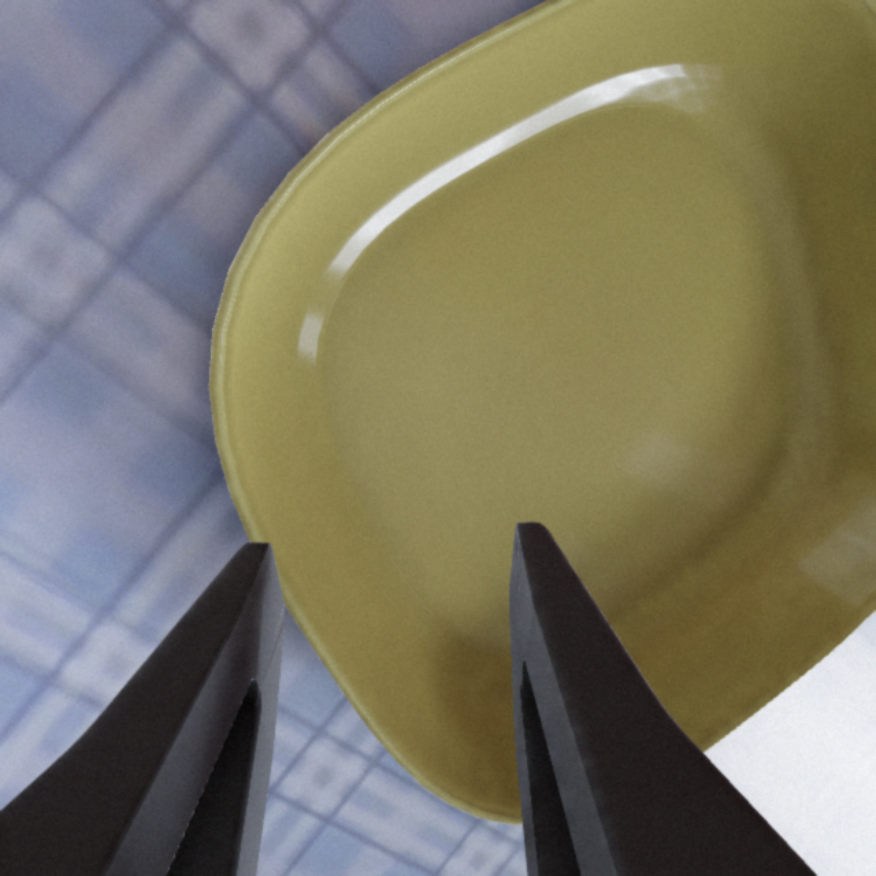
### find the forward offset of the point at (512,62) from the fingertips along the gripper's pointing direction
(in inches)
Roughly 2.8 in.

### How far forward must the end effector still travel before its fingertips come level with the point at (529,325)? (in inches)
About 2.8 in, forward only.

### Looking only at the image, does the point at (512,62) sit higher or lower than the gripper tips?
The point at (512,62) is higher in the image.

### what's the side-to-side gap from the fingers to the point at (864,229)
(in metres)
0.094 m right, more or less.

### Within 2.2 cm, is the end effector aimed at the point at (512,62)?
No.

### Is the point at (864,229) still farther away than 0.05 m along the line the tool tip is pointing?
Yes.

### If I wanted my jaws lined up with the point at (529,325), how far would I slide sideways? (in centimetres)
Looks like 2.3 cm right.

